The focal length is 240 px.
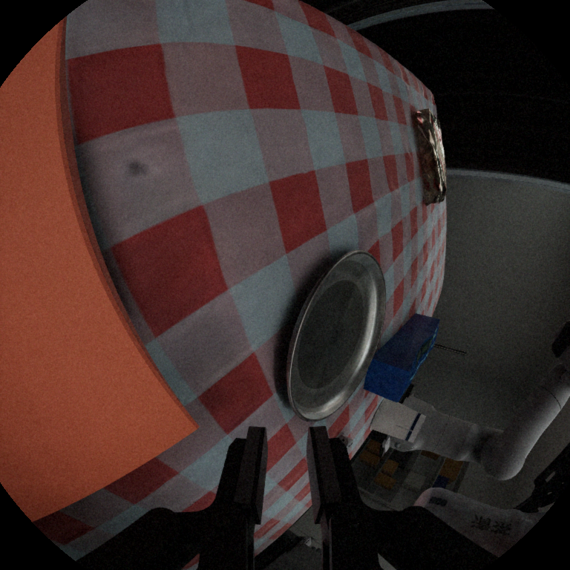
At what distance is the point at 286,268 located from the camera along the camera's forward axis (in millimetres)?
134

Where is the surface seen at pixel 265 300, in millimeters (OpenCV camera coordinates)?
(-10, 9, 127)

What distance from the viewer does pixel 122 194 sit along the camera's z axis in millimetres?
68

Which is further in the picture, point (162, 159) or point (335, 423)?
point (335, 423)

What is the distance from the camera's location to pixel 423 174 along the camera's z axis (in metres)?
0.30

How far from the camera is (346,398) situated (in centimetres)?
20.1

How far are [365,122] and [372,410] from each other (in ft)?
1.31

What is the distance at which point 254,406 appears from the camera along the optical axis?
136mm

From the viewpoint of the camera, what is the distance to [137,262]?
0.249ft

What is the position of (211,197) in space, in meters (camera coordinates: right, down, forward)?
(-0.031, -0.037, 0.093)

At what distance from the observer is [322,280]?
0.13 metres

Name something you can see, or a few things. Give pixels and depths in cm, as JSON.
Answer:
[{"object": "shiny snack bag", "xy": [431, 187], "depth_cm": 30.6}, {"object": "white paper cup", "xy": [392, 415], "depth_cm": 33.8}, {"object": "blue cracker box", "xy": [407, 346], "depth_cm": 28.1}, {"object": "metal plate", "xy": [330, 365], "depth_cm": 19.1}]

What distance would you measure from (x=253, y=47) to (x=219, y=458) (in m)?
0.24

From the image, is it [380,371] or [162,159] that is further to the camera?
[380,371]

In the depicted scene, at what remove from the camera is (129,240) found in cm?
7.3

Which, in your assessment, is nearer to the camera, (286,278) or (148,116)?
(148,116)

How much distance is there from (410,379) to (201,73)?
1.150ft

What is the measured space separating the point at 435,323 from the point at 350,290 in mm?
263
